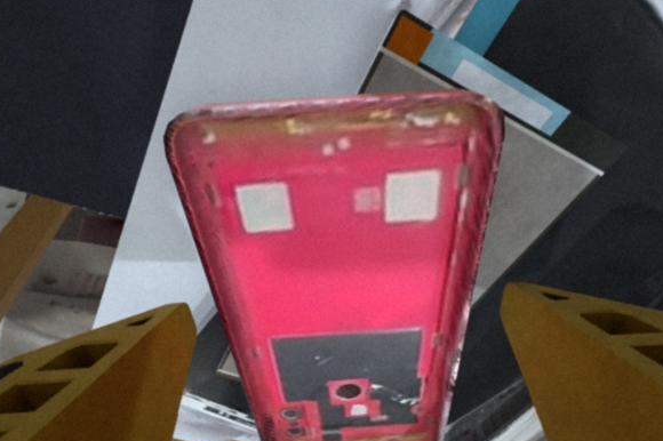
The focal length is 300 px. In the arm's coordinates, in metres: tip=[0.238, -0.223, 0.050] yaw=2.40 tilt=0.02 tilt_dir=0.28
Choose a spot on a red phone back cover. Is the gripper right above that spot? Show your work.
Red phone back cover: at (294, 264)
Where the gripper would land: (346, 289)
Gap right in the picture ≈ -0.016 m
Gap up in the picture ≈ 0.011 m
Picture right, in the arm's axes = (cos(yaw), sin(yaw)) = (cos(2.40), sin(2.40)) = (-0.737, 0.675)
Picture up, in the arm's axes = (-sin(yaw), cos(yaw)) = (-0.675, -0.737)
Move = gap right · picture right + gap up · picture up = -0.016 · (-0.737, 0.675) + 0.011 · (-0.675, -0.737) = (0.004, -0.019) m
Target = tip + move = (0.238, -0.223) + (0.004, -0.019) = (0.242, -0.242) m
Length of the move = √(0.004² + (-0.019)²) = 0.019 m
Lined up (within 0.02 m)? 0.019 < 0.02, so yes
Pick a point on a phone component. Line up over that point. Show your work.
Phone component: at (544, 173)
Where the gripper would land: (346, 289)
Gap right in the picture ≈ 0.055 m
Gap up in the picture ≈ 0.037 m
Picture right, in the arm's axes = (cos(yaw), sin(yaw)) = (cos(2.40), sin(2.40)) = (-0.737, 0.675)
Picture up, in the arm's axes = (-sin(yaw), cos(yaw)) = (-0.675, -0.737)
Move = gap right · picture right + gap up · picture up = 0.055 · (-0.737, 0.675) + 0.037 · (-0.675, -0.737) = (-0.066, 0.010) m
Target = tip + move = (0.238, -0.223) + (-0.066, 0.010) = (0.172, -0.213) m
Length of the move = √((-0.066)² + 0.010²) = 0.067 m
Lined up already (within 0.02 m)? 0.067 ≥ 0.02, so no
